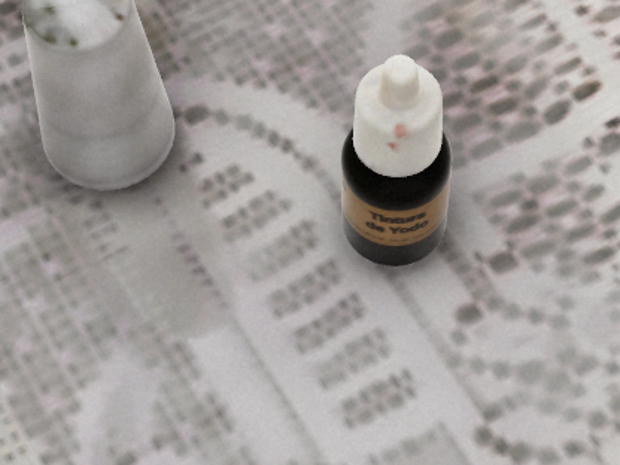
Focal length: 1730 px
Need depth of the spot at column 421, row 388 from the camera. about 0.379 metres
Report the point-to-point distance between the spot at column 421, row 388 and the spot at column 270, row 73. about 0.088 metres
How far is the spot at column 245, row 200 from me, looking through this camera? about 0.400 metres
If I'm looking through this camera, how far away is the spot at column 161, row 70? about 0.417 metres
